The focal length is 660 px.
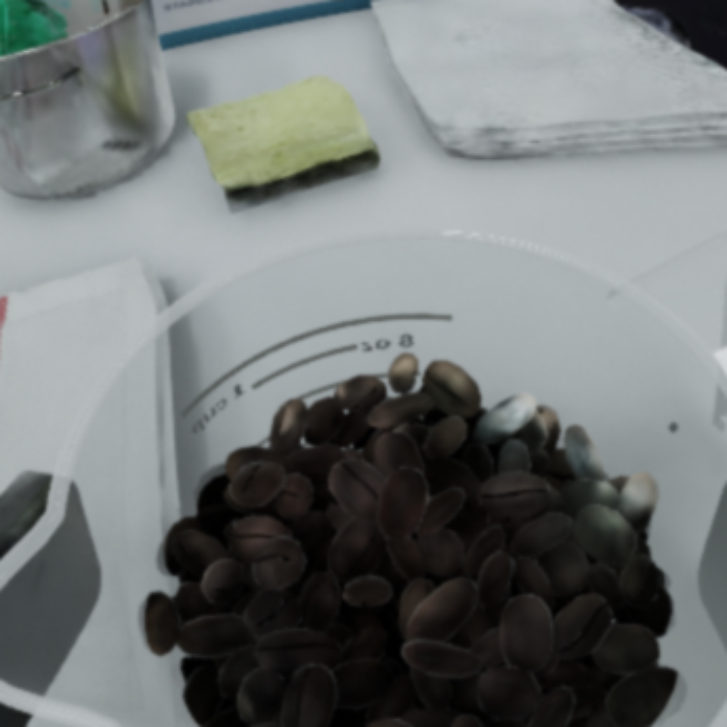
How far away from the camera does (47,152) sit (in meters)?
0.23

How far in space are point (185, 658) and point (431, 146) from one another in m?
0.22

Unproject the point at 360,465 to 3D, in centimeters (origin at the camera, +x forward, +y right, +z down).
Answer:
(9.6, -0.1, 1.5)

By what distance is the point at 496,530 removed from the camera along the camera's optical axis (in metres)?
0.09

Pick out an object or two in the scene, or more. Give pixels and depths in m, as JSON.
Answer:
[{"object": "silver metal container", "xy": [106, 99], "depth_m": 0.224}, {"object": "small white folded cloth", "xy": [559, 32], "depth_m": 0.295}, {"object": "clear measuring cup", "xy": [171, 417], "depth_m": 0.094}]

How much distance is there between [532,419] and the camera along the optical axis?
108 millimetres

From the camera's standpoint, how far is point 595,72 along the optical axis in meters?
0.27

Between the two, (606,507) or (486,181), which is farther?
(486,181)

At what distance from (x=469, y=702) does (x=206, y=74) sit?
0.31m

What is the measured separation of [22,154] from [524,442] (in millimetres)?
220

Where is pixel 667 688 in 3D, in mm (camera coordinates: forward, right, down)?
(72, 37, 43)

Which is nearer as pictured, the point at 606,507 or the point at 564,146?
the point at 606,507

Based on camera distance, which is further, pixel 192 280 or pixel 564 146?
pixel 564 146

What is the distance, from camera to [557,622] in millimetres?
79

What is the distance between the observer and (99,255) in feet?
0.74

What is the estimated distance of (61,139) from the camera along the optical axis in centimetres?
22.4

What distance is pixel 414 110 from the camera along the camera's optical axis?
271 mm

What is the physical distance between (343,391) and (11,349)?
0.434 feet
